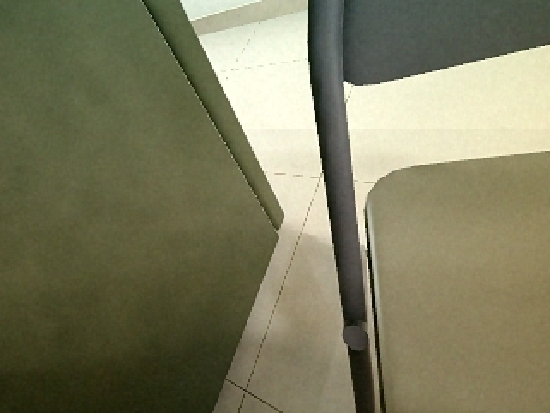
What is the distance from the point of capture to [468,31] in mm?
189

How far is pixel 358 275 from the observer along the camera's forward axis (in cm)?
26.9

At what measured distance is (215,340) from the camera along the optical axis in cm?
57.9

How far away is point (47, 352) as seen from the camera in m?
0.26

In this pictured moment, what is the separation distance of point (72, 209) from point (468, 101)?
103.5cm

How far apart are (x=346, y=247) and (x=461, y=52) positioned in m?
0.15

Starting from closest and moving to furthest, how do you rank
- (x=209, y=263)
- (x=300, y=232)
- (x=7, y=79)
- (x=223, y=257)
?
(x=7, y=79) < (x=209, y=263) < (x=223, y=257) < (x=300, y=232)

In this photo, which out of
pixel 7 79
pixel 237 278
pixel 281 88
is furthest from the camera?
pixel 281 88

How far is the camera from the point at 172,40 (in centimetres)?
36.0

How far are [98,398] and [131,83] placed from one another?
39.9 cm

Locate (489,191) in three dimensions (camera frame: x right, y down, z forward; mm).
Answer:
(176, -14, 296)

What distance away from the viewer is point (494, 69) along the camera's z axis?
38.46 inches

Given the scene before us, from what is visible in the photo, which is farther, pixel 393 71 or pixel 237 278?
pixel 237 278

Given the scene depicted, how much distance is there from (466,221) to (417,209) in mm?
36

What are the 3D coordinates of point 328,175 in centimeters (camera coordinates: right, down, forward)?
(3.5, -2.4, 23.1)

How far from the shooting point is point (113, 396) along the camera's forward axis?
1.166 feet

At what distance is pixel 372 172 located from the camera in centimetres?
89.2

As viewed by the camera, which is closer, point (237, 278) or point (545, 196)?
point (545, 196)

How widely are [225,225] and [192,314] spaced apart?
0.565 feet

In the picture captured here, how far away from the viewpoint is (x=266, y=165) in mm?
1013

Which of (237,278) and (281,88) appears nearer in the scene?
(237,278)

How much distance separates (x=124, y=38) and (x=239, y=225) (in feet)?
1.28

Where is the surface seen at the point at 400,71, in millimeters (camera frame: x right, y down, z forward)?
(74, -86, 203)
